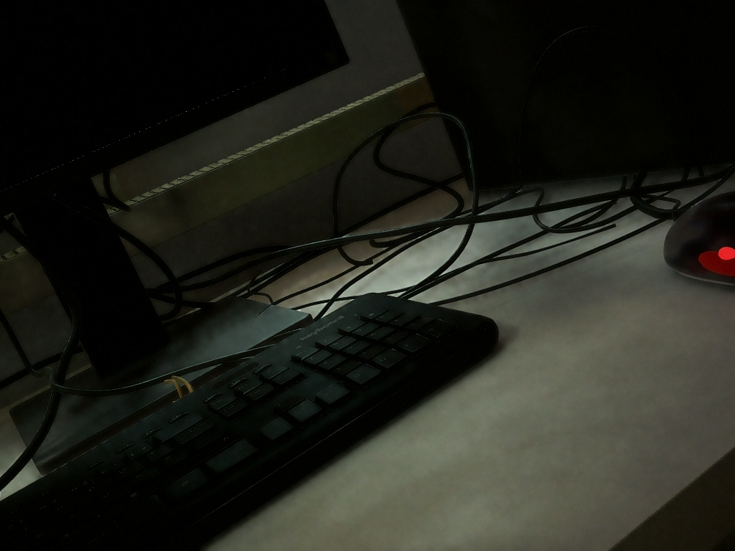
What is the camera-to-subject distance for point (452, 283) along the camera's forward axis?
2.218ft

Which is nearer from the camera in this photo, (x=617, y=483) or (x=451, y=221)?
(x=617, y=483)

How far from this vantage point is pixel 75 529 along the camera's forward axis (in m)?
0.448

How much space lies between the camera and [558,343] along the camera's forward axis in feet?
1.573

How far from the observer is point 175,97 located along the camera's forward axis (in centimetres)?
71.0

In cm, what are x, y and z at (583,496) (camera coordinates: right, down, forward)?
(8.4, 8.6, 32.9)

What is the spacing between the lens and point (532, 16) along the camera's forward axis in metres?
0.773

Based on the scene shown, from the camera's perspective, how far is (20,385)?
3.099 feet

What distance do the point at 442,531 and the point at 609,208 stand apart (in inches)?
16.26

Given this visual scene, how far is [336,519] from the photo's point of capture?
1.281ft

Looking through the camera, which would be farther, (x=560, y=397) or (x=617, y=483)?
(x=560, y=397)

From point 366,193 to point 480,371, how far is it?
676 mm

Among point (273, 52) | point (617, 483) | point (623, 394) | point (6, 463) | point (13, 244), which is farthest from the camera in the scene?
point (13, 244)

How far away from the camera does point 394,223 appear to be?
100.8 cm

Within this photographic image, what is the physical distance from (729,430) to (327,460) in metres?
0.204

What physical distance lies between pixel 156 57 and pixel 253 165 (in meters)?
0.298

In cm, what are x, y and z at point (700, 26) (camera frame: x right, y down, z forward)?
(24.8, -18.6, 63.3)
